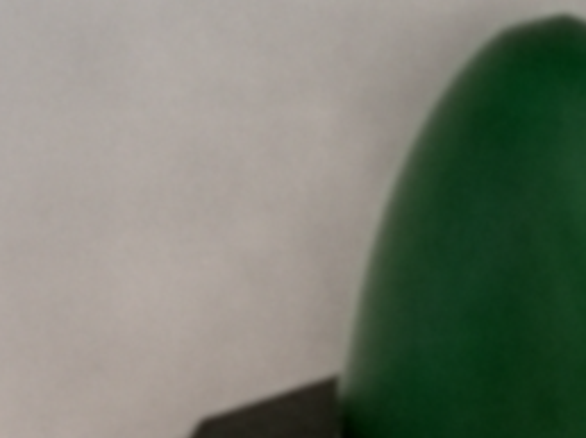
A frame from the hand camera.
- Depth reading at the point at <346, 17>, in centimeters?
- About 10.1cm.
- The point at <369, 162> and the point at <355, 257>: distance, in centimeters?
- About 0.8cm.
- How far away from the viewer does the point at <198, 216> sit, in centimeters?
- About 10.6cm.
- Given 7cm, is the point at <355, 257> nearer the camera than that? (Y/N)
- N.
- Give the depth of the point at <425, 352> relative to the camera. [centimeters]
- About 5.7cm.
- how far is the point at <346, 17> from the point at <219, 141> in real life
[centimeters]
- About 1.4cm.
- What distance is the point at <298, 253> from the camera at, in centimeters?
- About 10.7cm.
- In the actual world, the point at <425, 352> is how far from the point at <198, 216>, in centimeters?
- About 5.2cm.
